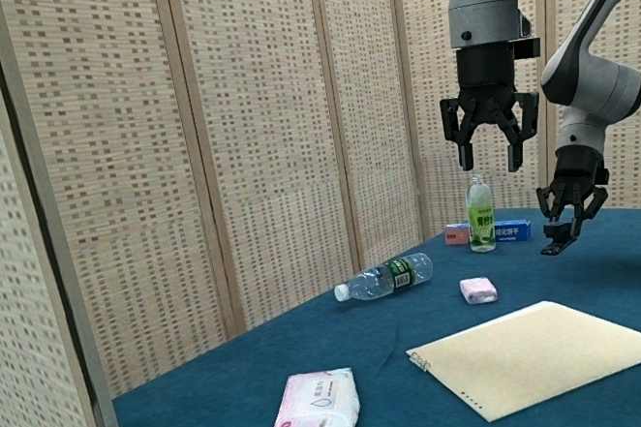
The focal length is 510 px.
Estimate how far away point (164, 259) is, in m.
1.093
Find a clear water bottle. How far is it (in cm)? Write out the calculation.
Pixel: (407, 269)
Edges: (385, 263), (394, 292)
Apparent size = sqrt((394 - 385)^2 + (292 - 263)^2) = 30 px
Real size: about 6.2 cm
Distance = focal length * real size / apparent size = 510 * 6.2 / 30 = 105.4 cm
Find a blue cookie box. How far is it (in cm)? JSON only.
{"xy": [520, 234], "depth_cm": 130.0}
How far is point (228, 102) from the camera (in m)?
1.202
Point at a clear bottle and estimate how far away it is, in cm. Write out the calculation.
Pixel: (478, 201)
Edges: (476, 174), (483, 251)
Apparent size = sqrt((483 - 476)^2 + (251 - 174)^2) = 77 px
Real size: about 19.0 cm
Distance = focal length * real size / apparent size = 510 * 19.0 / 77 = 125.8 cm
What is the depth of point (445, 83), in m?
1.829
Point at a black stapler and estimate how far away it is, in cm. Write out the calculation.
Pixel: (563, 235)
Edges: (558, 221), (558, 254)
Apparent size = 254 - 221 = 33 px
Real size: about 5.9 cm
Distance = focal length * real size / apparent size = 510 * 5.9 / 33 = 91.2 cm
